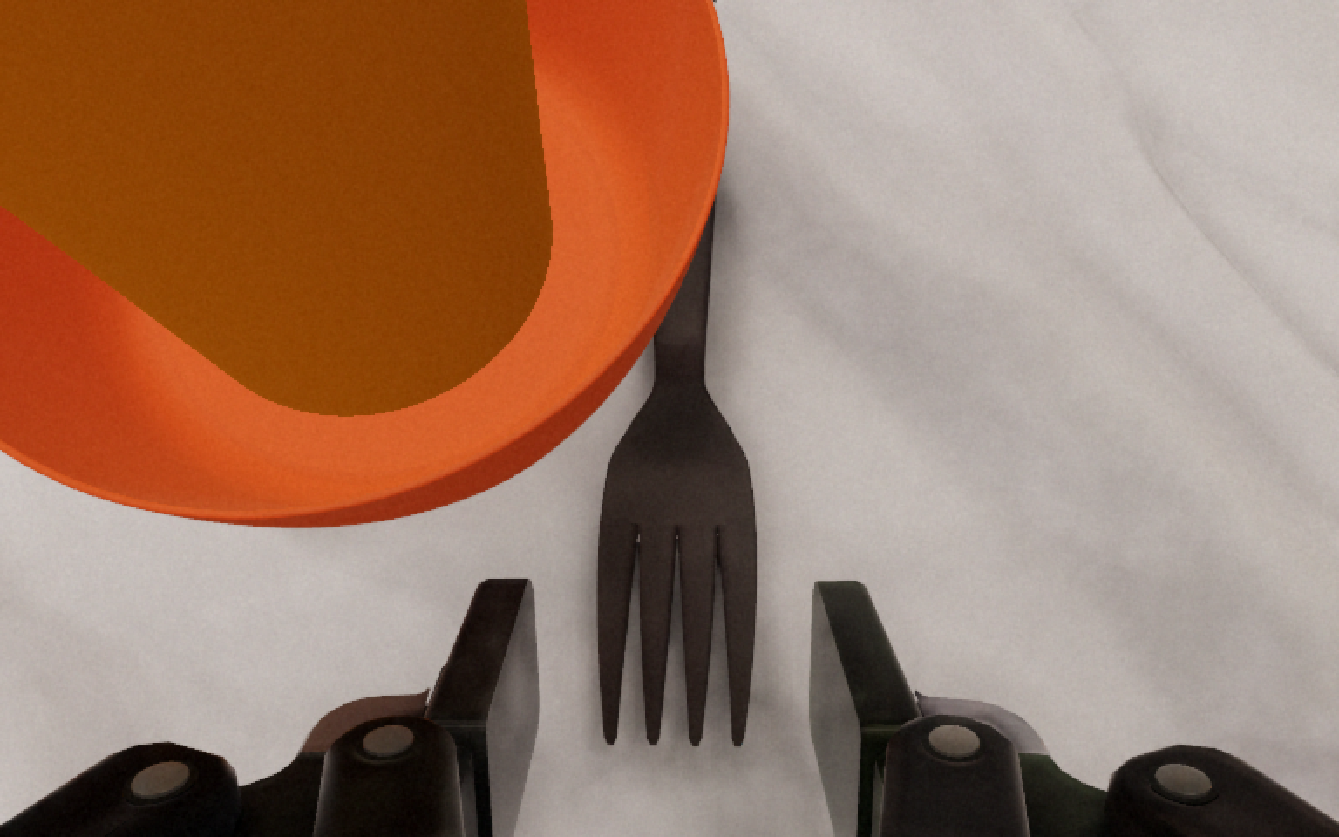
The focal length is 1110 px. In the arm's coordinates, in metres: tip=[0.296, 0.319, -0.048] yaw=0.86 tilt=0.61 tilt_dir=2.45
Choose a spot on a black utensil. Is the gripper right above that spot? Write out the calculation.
Black utensil: at (684, 475)
Where the gripper would land: (673, 666)
Error right in the picture ≈ 0.002 m
Error up in the picture ≈ 0.031 m
Picture right, in the arm's axes = (cos(yaw), sin(yaw)) = (cos(0.86), sin(0.86)) = (0.652, 0.758)
Picture up, in the arm's axes = (-sin(yaw), cos(yaw)) = (-0.758, 0.652)
Move = error right * picture right + error up * picture up = 0.002 * (0.652, 0.758) + 0.031 * (-0.758, 0.652) = (-0.022, 0.022) m
New position = tip + move = (0.296, 0.319) + (-0.022, 0.022) = (0.274, 0.341) m
Length of the move = sqrt((-0.022)^2 + 0.022^2) = 0.031 m
Lined up (within 0.02 m)? 0.031 >= 0.02, so no
